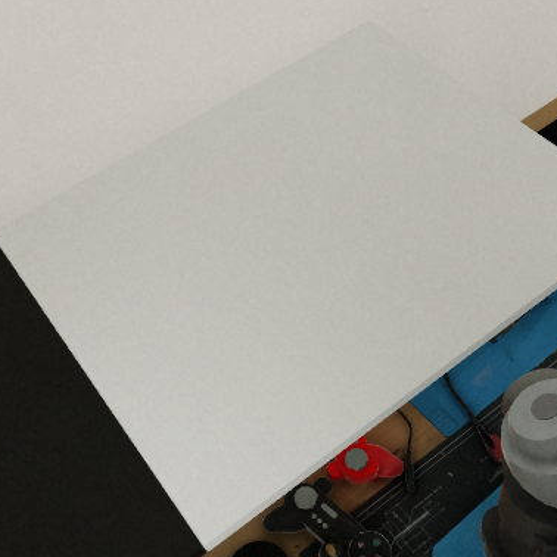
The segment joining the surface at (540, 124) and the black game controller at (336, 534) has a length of 826 mm.
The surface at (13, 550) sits 523 mm from the camera.
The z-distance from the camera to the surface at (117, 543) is 519 mm.
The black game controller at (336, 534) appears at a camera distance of 799 mm.
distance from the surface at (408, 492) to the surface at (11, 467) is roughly 508 mm
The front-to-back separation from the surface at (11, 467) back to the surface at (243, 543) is 280 mm.
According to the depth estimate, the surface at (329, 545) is 775 mm from the camera.
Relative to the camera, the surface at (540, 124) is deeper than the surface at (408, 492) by 377 mm.
